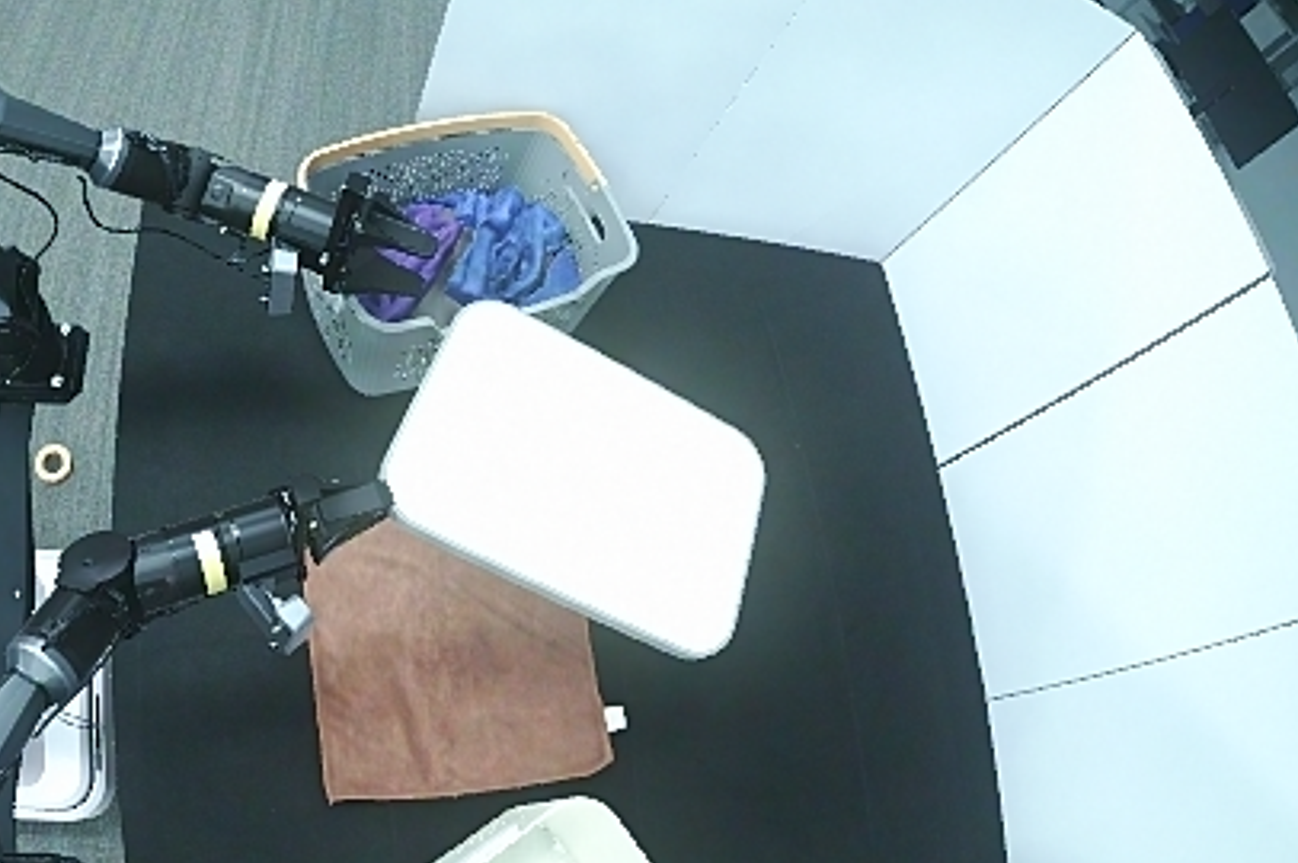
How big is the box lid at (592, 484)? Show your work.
Physical size ≈ 34.2 cm
Endpoints: (415, 396), (747, 562)
Size in the image = √((747 - 415)² + (562 - 396)²) = 371 px
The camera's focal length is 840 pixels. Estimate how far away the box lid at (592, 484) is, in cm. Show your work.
Distance = focal length × physical size / size in the image = 840 × 34.2 / 371 = 77.4 cm
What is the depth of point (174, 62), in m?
1.950
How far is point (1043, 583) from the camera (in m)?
1.108
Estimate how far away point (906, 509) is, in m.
1.258
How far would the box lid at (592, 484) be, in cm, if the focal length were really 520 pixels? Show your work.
Distance = focal length × physical size / size in the image = 520 × 34.2 / 371 = 47.9 cm
